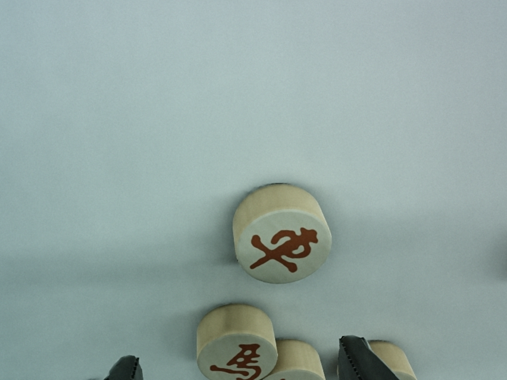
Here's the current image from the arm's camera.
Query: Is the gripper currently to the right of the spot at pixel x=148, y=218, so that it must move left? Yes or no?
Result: yes
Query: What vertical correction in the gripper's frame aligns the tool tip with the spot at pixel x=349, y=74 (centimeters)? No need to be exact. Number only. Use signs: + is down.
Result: -5
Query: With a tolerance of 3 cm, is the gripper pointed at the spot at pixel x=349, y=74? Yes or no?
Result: no
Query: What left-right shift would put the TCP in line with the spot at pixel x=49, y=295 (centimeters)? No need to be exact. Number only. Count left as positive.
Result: 5
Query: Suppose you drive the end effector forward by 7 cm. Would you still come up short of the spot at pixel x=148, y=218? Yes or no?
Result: no
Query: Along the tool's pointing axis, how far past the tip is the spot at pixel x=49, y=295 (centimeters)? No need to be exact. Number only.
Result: 4
